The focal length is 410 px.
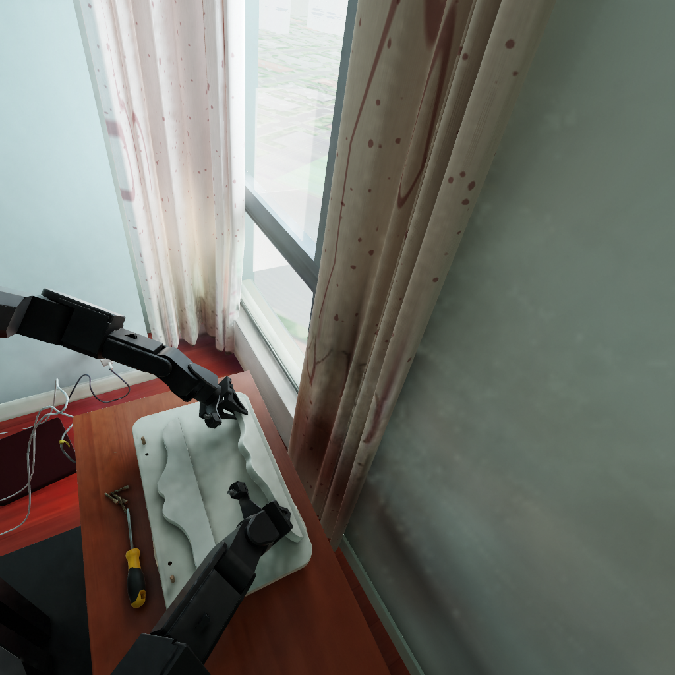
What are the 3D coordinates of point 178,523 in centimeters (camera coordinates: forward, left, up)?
(84.9, 32.9, -38.4)

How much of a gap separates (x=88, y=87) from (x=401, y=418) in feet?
4.28

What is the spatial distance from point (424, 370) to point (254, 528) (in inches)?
18.10

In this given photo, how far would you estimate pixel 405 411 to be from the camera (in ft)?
3.27

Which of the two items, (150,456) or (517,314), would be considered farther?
(150,456)

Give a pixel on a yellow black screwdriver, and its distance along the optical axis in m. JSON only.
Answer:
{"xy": [138, 595], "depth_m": 0.801}

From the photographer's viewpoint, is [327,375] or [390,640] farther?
[390,640]

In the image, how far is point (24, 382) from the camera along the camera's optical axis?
1.73m

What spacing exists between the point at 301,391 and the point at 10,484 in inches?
48.69

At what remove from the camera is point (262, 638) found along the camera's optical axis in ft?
2.65

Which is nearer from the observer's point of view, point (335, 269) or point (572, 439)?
point (572, 439)

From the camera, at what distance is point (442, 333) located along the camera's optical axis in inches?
32.00

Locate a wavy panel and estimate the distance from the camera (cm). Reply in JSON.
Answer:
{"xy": [265, 471], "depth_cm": 93.2}

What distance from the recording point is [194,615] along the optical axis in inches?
22.53

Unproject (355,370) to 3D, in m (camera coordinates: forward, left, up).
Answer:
(1.051, -0.046, -0.085)

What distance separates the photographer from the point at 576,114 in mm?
507

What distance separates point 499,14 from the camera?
481 mm

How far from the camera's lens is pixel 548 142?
54.4cm

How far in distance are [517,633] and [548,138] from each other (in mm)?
943
